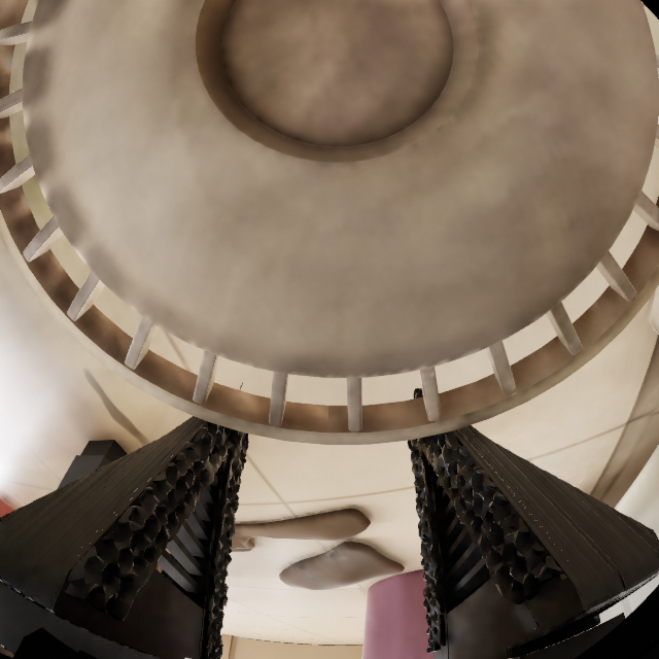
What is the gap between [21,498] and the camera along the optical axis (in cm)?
39.6

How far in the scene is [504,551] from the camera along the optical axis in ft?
0.125

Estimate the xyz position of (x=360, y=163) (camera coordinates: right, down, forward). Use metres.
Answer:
(0.004, -0.021, 0.040)

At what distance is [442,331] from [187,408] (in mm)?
52

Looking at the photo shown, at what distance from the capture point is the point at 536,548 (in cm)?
3.1

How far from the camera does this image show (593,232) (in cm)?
4.2

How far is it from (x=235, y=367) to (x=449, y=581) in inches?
5.73

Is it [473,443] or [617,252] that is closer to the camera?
[473,443]

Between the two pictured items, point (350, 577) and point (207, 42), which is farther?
point (350, 577)

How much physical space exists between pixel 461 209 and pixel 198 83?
1.56 inches

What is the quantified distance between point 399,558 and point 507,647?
37.4cm

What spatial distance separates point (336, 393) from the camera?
7.27 inches

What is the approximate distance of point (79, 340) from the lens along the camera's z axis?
57mm

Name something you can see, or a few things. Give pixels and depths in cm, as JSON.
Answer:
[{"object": "grey-brown slab", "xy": [355, 564], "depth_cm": 30.0}]

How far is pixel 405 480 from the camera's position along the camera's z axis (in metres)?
0.231

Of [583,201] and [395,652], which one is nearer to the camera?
[583,201]

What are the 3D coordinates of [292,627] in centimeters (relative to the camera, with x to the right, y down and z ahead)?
(-10.9, 89.3, 73.4)

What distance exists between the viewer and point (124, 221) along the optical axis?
4.4cm
